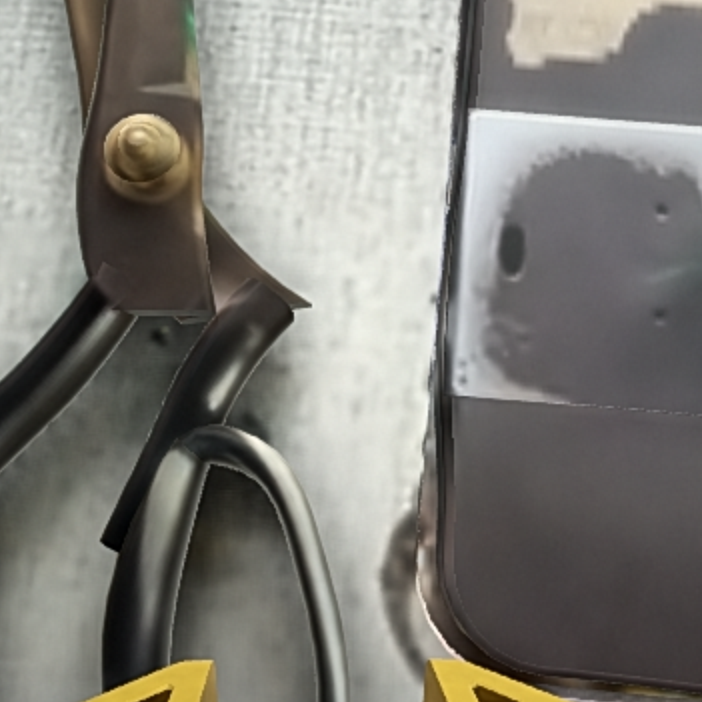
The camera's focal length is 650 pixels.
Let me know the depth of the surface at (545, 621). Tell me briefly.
The distance between the lens and the surface at (545, 621) is 4.9 inches.
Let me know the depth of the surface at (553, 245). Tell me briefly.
The distance between the lens and the surface at (553, 245) is 5.6 inches.
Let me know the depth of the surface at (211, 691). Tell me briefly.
The distance between the lens and the surface at (211, 691) is 3.2 inches.
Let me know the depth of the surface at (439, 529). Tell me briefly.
The distance between the lens and the surface at (439, 529) is 5.2 inches.
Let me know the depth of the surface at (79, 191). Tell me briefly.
The distance between the lens and the surface at (79, 191) is 4.8 inches.
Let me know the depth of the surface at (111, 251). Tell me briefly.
The distance between the lens and the surface at (111, 251) is 4.7 inches.
